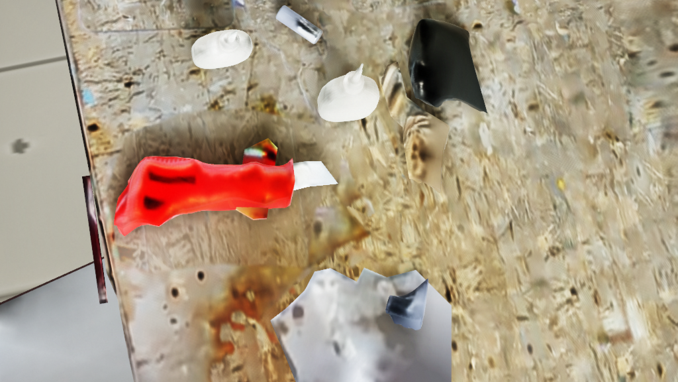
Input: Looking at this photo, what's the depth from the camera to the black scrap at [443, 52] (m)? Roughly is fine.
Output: 1.5
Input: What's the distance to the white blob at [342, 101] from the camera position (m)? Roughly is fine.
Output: 1.4
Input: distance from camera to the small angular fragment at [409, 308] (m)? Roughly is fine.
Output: 1.4
